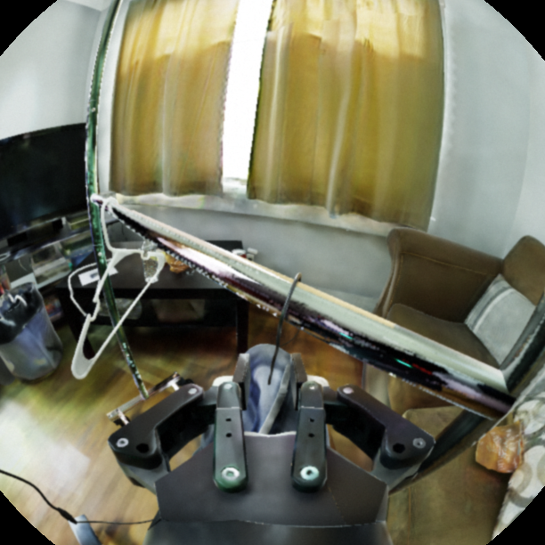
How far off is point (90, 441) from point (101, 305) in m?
0.683

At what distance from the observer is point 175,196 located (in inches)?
48.46

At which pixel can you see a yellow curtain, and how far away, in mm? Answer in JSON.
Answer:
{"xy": [363, 64], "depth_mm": 745}

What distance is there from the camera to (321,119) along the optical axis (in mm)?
1003

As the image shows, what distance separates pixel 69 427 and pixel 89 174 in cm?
100.4

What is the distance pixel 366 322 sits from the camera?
105 millimetres

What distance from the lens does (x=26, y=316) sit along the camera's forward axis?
0.668 meters

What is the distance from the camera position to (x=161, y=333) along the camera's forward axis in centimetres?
124.4

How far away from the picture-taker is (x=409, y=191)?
1.040 meters

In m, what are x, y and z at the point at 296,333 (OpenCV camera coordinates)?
(0.142, 0.367, 1.401)

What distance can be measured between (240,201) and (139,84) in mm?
1027

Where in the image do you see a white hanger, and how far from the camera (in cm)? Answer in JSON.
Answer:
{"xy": [83, 364], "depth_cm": 27.6}

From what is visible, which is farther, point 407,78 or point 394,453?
point 407,78

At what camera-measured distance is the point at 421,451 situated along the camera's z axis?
0.061 m

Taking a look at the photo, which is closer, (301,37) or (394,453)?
(394,453)

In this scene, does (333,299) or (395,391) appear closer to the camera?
(333,299)

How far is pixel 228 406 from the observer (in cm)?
9.7

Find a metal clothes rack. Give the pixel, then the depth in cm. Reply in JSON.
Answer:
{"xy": [400, 358], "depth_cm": 9.2}

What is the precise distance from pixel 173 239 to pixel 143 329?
129.9cm

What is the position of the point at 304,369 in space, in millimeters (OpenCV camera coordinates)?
(19, 59, 136)
